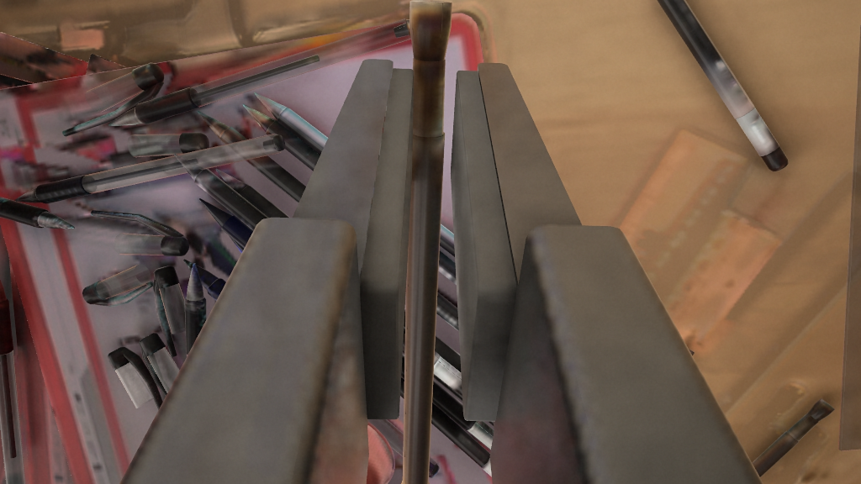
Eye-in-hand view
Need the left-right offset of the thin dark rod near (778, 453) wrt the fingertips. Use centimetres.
Something like 14.0 cm right.

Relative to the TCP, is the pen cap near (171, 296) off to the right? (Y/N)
N.

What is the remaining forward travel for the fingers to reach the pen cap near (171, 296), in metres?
The pen cap near (171, 296) is 0.098 m ahead.

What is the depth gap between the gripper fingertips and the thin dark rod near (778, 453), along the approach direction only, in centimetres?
Still 5.1 cm.

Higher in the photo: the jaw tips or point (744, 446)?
In the photo, the jaw tips appear higher than point (744, 446).

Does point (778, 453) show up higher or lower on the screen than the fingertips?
Point (778, 453) is lower in the image.

